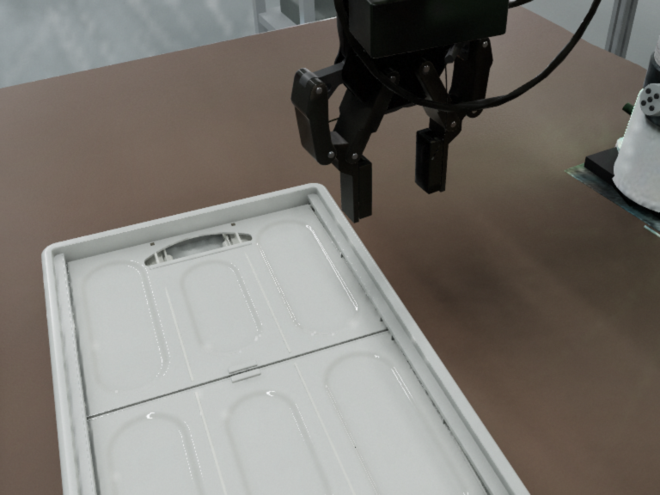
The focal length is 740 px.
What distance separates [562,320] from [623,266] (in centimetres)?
10.5

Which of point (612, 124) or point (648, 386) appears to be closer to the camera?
point (648, 386)

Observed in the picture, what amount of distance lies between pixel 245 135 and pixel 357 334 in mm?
422

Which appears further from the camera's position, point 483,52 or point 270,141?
point 270,141

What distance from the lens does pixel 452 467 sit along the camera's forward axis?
0.512 metres

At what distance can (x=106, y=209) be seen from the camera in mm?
833

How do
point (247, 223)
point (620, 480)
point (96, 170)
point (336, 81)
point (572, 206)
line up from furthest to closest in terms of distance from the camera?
point (96, 170) → point (572, 206) → point (247, 223) → point (620, 480) → point (336, 81)

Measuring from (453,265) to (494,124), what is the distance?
29.5cm

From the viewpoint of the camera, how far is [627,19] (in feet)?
5.939

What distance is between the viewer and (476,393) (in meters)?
0.604

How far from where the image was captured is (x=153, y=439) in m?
0.543

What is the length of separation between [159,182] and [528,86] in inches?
21.15

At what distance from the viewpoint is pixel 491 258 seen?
0.739 m

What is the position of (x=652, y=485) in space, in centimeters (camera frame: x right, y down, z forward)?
(23.3, 17.2, 53.1)

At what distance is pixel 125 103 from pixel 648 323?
739 mm

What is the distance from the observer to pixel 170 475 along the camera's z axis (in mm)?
517

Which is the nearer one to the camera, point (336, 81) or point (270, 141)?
point (336, 81)

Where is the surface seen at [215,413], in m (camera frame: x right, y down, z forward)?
(-0.087, 0.126, 0.556)

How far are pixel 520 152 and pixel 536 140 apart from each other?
0.122 ft

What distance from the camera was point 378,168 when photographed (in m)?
0.877

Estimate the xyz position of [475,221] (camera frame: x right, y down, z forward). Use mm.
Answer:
(156, -28, 788)

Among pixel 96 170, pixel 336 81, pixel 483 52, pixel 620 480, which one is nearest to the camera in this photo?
pixel 336 81

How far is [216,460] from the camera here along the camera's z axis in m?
0.523
